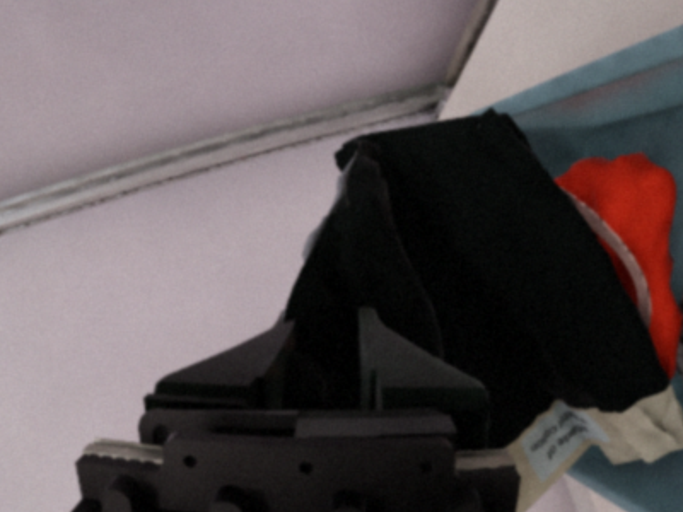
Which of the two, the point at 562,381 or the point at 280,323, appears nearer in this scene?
the point at 280,323

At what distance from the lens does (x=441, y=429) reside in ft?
0.320

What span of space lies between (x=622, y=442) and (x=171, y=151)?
467 mm

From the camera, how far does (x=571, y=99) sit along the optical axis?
22.0 centimetres

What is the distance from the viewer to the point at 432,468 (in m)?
0.089

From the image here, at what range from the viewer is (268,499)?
0.091 meters

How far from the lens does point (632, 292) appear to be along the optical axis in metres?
0.259

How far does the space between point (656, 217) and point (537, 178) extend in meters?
0.063

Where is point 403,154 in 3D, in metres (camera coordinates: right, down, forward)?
(0.029, -0.047, 0.255)

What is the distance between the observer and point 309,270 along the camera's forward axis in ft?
0.593

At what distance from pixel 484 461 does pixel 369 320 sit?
73 mm

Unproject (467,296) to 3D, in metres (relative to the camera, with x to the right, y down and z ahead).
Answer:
(0.060, 0.019, 0.261)

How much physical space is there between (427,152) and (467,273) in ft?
0.198

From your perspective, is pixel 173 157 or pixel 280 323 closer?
pixel 280 323

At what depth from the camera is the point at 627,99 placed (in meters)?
0.225

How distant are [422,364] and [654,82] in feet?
0.499

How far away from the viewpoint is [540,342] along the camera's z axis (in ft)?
0.807

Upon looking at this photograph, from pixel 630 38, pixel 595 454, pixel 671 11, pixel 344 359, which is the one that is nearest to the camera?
pixel 344 359

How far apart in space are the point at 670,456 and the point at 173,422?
0.281 metres

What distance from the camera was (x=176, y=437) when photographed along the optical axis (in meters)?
0.090

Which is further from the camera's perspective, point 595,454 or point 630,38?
point 595,454

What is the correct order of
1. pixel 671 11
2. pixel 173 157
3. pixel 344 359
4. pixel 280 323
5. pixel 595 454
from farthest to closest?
pixel 173 157
pixel 595 454
pixel 671 11
pixel 344 359
pixel 280 323

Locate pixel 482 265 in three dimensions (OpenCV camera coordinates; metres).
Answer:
(0.064, 0.005, 0.247)
